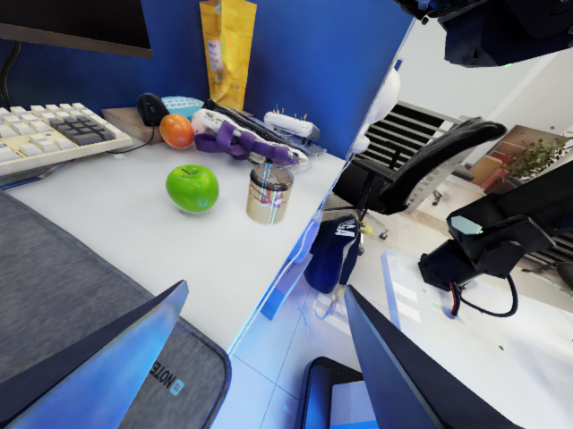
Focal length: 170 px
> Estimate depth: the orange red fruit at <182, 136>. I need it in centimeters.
The orange red fruit at <182, 136> sits about 40.9 cm away.
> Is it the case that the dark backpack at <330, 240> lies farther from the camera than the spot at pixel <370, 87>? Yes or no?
Yes.
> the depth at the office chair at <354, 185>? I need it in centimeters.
Its depth is about 115.8 cm.
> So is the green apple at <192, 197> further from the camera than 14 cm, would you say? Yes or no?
Yes.
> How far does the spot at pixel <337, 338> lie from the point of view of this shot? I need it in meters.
It's 0.874 m away.
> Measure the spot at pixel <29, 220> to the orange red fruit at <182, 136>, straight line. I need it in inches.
11.4 in
